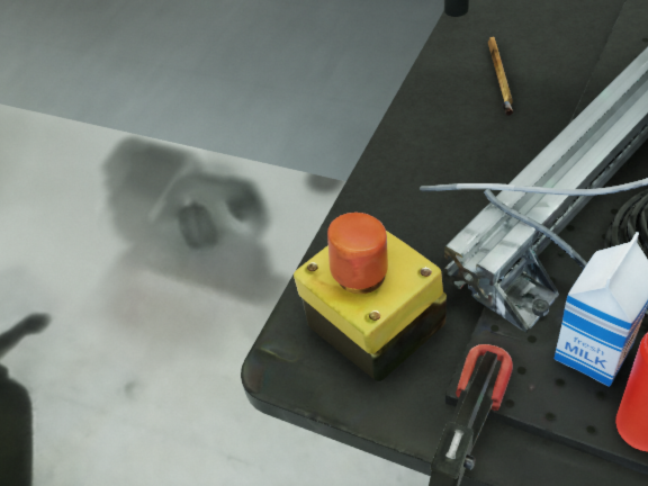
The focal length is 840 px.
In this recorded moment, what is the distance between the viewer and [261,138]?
175.7cm

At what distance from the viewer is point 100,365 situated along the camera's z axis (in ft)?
4.718

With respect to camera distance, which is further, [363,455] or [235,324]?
[235,324]

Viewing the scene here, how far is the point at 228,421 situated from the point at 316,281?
2.785 feet

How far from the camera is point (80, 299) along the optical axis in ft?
5.025

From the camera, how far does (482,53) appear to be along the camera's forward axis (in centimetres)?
78.2

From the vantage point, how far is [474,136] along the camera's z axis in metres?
0.714

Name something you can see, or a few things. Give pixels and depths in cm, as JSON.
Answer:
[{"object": "pencil", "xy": [492, 45], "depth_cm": 77.2}, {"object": "black clamp", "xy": [446, 466], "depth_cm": 47.7}, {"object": "yellow red emergency button box", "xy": [381, 322], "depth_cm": 52.9}]

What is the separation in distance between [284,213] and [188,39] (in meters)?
0.622

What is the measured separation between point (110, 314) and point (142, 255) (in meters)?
0.138

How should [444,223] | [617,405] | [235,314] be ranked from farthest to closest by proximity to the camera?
[235,314] → [444,223] → [617,405]

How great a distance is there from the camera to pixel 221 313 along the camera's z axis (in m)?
1.484

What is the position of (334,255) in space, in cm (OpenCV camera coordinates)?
(0.7, 0.8, 52.4)

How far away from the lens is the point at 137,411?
1.375 m

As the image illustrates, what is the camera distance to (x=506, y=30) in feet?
2.623

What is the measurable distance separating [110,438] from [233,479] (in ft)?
0.726

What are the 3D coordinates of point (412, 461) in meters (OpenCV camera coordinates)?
(0.057, 0.142, 0.544)

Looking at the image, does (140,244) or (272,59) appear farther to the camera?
(272,59)
